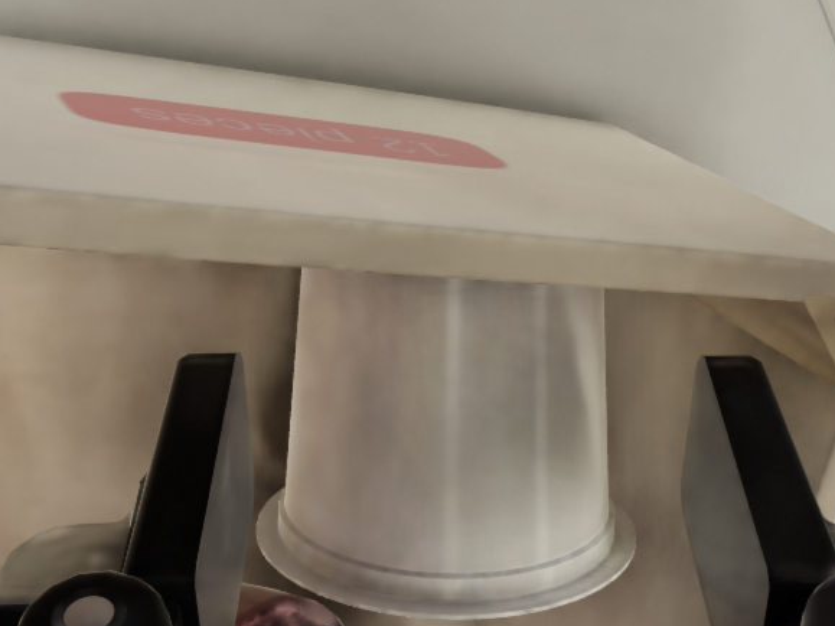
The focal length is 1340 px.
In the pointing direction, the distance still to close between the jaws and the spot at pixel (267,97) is two centimetres.
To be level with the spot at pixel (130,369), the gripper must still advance two centimetres.
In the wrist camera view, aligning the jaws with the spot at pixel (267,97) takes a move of two centimetres left and three centimetres up.
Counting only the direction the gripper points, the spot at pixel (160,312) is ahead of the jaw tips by two centimetres.
